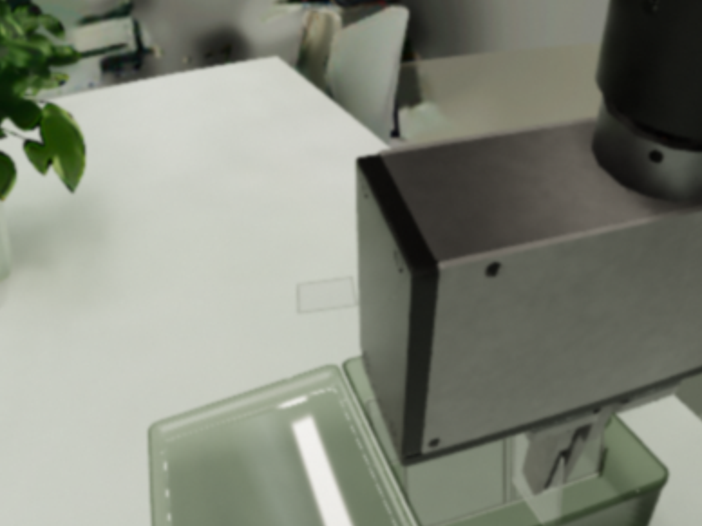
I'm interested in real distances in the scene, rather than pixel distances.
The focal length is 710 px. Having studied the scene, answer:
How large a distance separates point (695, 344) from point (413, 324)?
0.108 metres

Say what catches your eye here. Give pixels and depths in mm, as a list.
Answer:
- clear short divider (342,297): 571 mm

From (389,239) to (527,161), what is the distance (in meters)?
0.043

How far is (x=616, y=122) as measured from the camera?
6.30 inches

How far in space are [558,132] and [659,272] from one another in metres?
0.046

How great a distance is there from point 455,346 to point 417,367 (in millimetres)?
11

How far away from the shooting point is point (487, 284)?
0.507ft

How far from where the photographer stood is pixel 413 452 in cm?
19.9

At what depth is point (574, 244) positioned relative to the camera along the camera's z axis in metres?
0.154

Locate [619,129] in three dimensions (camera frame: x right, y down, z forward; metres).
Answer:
(0.064, -0.032, 0.160)

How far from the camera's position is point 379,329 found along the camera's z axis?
7.55 inches

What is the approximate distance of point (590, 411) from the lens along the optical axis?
214 mm

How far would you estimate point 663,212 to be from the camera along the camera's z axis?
158 millimetres

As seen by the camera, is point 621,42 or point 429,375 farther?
point 429,375

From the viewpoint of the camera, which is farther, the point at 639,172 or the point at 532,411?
the point at 532,411

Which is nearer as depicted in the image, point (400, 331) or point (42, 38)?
point (400, 331)

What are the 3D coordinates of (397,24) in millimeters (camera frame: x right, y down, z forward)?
(87, -468, 1335)

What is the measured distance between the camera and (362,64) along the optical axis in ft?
4.325
